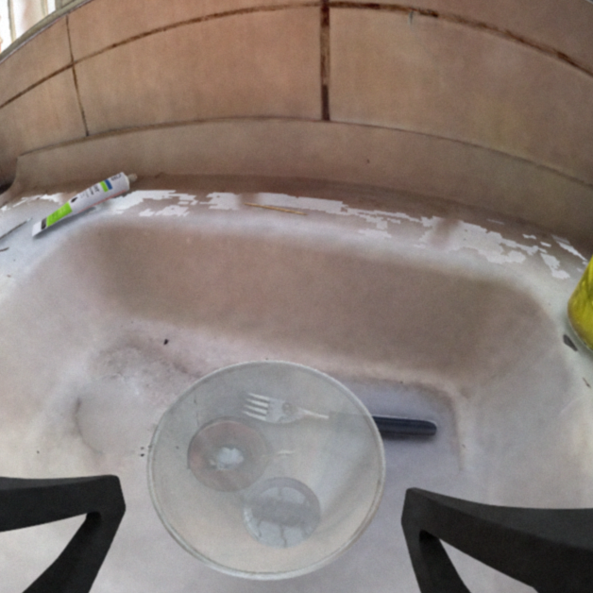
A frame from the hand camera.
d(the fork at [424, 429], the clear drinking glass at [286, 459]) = 11.5 centimeters
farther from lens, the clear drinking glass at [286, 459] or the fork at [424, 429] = the fork
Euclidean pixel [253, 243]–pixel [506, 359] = 23.2 centimeters
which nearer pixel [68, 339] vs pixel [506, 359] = pixel [506, 359]
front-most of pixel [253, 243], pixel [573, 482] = pixel [573, 482]
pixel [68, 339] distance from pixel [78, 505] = 27.1 centimeters
